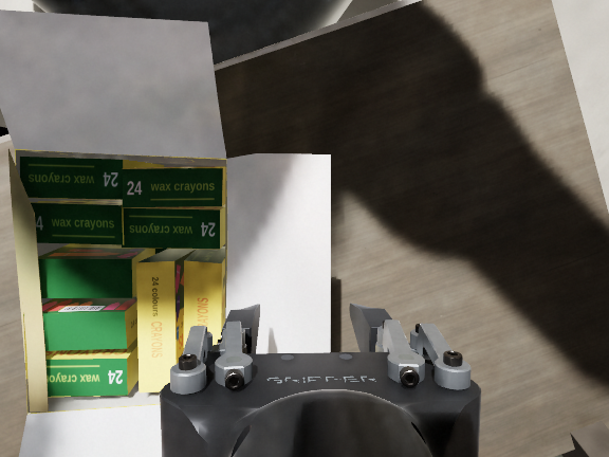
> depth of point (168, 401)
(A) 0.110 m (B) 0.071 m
A
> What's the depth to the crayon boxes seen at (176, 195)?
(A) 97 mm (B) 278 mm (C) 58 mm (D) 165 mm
B
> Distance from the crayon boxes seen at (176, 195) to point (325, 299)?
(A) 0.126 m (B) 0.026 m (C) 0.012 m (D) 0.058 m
A
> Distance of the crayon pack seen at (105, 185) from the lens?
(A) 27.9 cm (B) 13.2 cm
A
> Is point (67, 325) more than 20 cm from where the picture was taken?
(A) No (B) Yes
B
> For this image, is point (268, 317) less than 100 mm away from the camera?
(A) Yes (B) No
B
